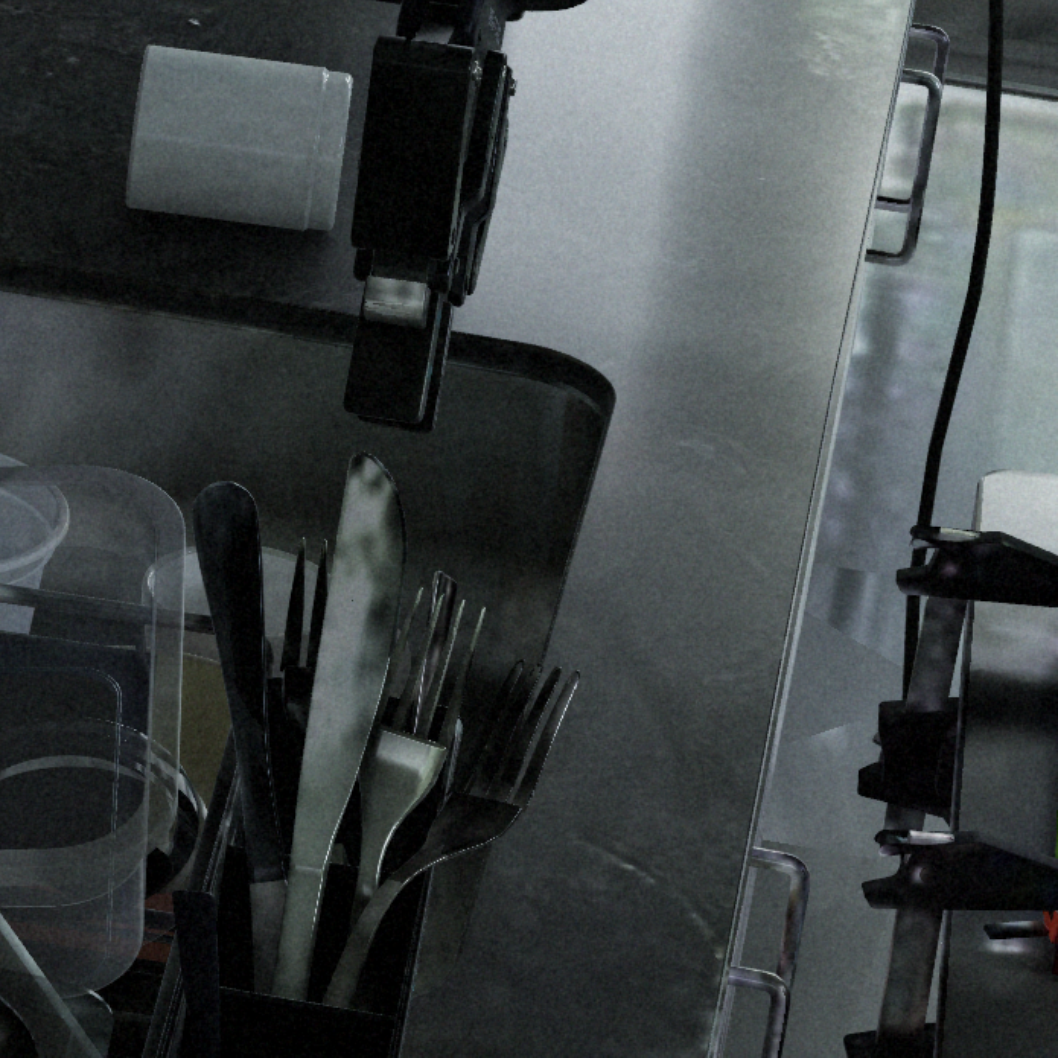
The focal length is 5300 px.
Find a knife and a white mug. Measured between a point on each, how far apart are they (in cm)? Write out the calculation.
Knife: at (376, 605), depth ~ 145.2 cm
White mug: at (212, 128), depth ~ 220.0 cm
Gap in the image plane ~ 18.7 cm
Depth gap = 220.0 - 145.2 = 74.8 cm
Total distance = sqrt(gap in the image plane**2 + depth gap**2) = sqrt(18.7**2 + 74.8**2) = 77.1 cm
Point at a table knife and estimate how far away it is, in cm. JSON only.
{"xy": [239, 529], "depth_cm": 146.4}
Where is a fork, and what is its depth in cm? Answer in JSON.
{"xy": [407, 760], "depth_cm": 145.7}
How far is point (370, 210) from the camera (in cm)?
142.3
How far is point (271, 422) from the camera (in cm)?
219.6
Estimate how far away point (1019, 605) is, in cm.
226.6
